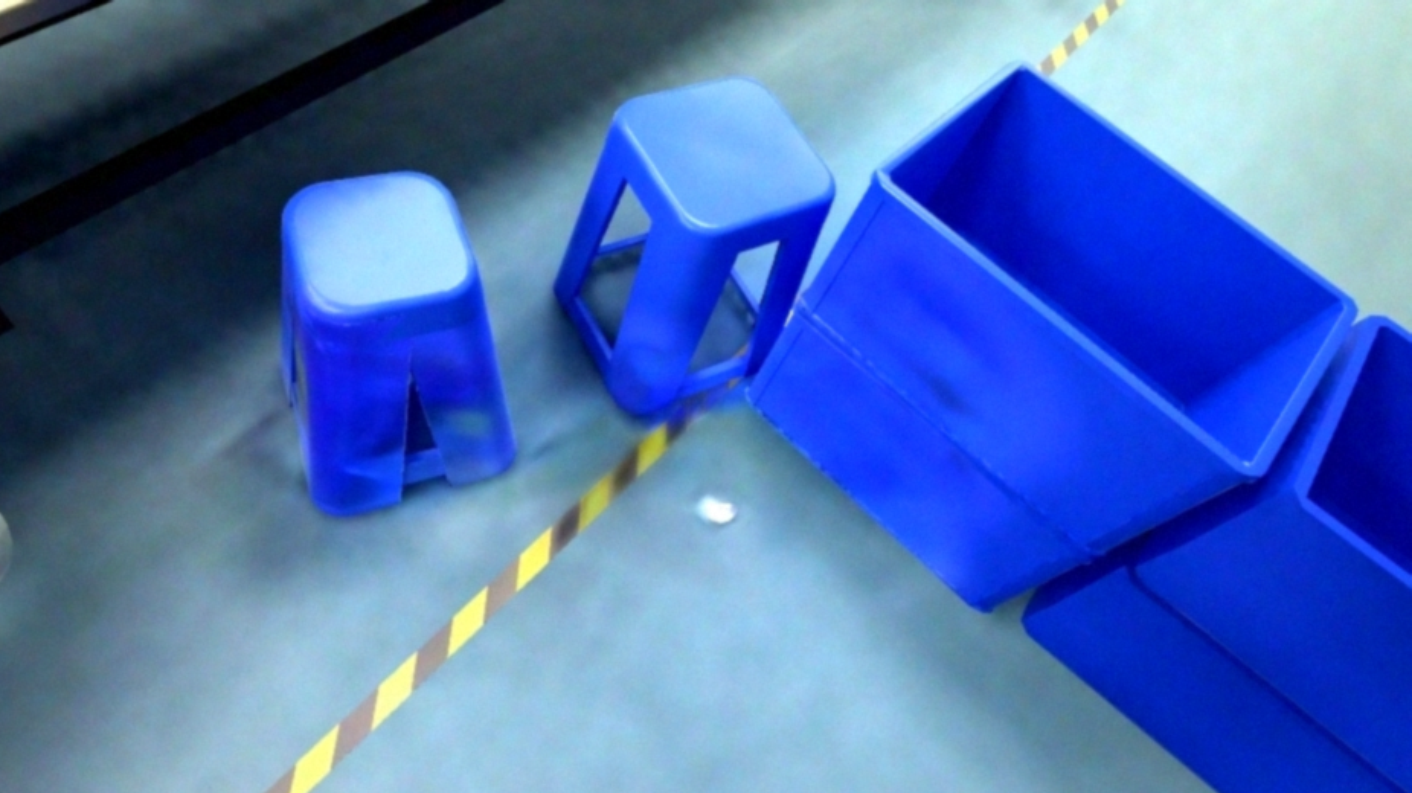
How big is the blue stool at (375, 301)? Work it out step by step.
True span ≈ 48.2 cm
Edge pixels: (349, 178), (414, 481)
Span in pixels = sqrt((414 - 349)^2 + (481 - 178)^2) = 310 px
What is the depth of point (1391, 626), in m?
1.03
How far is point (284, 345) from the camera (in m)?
1.36
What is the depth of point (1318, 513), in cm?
100.5
